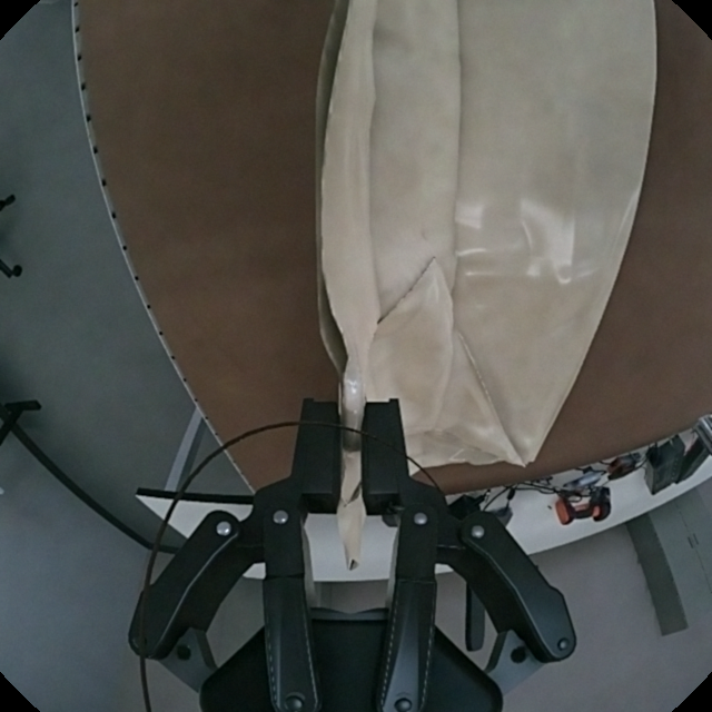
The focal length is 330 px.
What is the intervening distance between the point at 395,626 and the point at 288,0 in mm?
382

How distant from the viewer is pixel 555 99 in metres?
0.196

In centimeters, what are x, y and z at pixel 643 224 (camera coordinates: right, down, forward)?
(35.1, -16.1, 26.8)

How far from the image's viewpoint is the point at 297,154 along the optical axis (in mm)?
247

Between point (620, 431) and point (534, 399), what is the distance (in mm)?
322

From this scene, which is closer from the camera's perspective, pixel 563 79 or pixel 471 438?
pixel 563 79

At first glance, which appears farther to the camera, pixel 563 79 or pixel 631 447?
pixel 631 447

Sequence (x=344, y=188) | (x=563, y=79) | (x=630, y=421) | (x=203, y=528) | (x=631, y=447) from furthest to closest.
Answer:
1. (x=631, y=447)
2. (x=630, y=421)
3. (x=563, y=79)
4. (x=344, y=188)
5. (x=203, y=528)

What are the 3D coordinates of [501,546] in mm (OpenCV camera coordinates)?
(45, 59, 82)

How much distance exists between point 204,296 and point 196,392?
0.518 feet

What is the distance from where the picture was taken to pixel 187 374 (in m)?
0.402

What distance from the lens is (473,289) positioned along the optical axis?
323 millimetres

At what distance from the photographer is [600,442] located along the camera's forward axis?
0.540m

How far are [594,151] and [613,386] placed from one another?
0.391 metres

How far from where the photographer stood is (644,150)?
0.201 metres

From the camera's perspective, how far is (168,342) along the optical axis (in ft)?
1.209

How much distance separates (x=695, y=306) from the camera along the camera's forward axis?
0.334m
